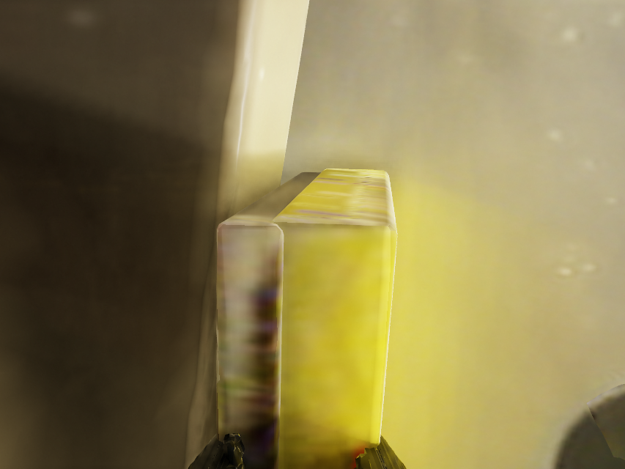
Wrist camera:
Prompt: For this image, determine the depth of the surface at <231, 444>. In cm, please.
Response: Approximately 7.4 cm

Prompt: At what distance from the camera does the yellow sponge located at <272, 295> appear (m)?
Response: Approximately 0.074 m

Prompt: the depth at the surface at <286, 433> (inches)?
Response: Approximately 3.2 in

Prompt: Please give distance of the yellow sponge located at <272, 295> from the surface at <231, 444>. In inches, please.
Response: Approximately 0.9 in

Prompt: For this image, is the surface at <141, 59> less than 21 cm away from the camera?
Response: Yes

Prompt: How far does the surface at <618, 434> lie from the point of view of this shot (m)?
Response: Approximately 0.147 m

